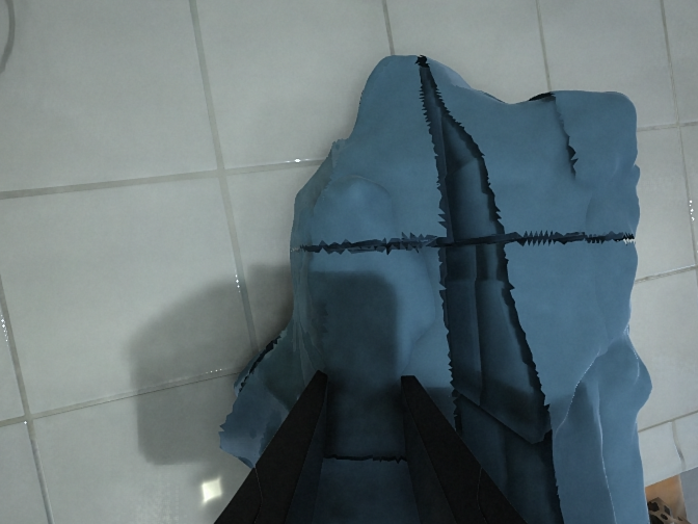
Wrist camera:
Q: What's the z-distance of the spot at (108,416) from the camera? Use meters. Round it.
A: Around 0.13 m.
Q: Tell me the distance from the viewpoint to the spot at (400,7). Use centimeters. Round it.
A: That's 15 cm.
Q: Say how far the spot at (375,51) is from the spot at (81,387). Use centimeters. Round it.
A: approx 25 cm
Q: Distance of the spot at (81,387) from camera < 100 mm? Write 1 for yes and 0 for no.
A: 0
